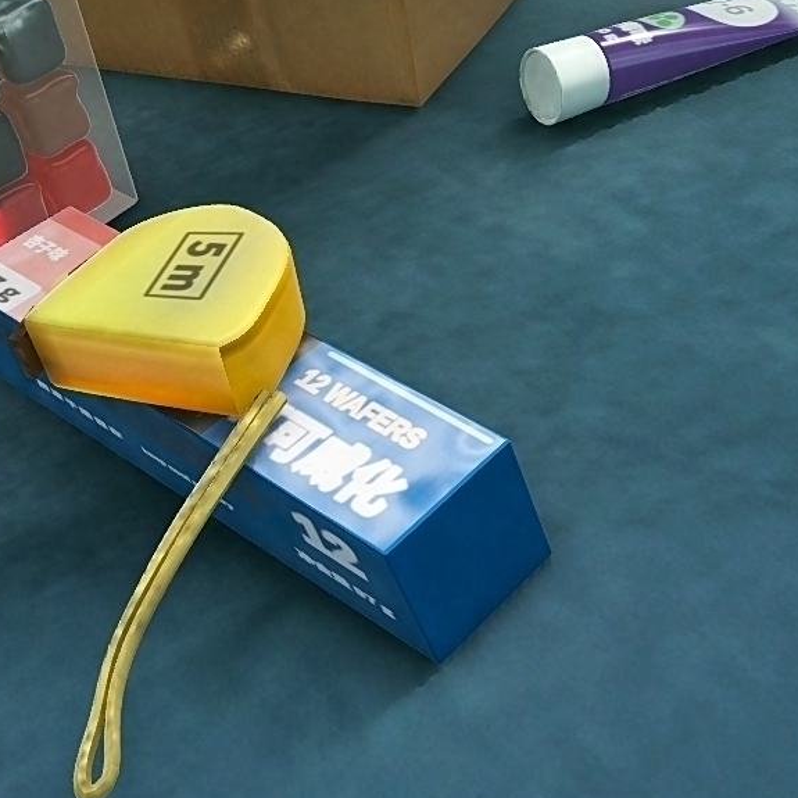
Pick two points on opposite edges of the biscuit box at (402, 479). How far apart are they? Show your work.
Physical size ≈ 6.5 cm
Edge pixels: (329, 592), (449, 408)
Size in pixels = √((449 − 329)² + (592 − 408)²) = 220 px
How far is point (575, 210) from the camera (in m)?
0.455
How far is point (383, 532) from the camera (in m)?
0.291
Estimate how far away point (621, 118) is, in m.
0.498
